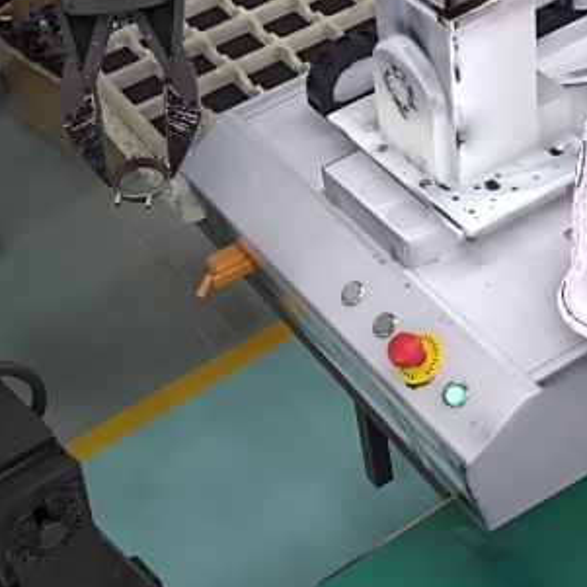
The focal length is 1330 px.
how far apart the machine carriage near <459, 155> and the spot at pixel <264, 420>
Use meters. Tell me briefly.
approx 1.18 m
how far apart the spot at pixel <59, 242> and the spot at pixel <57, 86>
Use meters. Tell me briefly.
approx 0.31 m
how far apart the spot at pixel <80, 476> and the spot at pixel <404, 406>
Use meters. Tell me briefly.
approx 0.53 m
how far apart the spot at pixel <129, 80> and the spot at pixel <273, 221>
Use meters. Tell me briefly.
approx 0.32 m
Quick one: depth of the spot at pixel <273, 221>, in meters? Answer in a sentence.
The spot at pixel <273, 221> sits about 1.16 m away.
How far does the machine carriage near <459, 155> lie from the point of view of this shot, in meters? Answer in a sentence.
It's 1.03 m away.
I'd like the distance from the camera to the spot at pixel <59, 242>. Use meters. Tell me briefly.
Roughly 2.56 m.
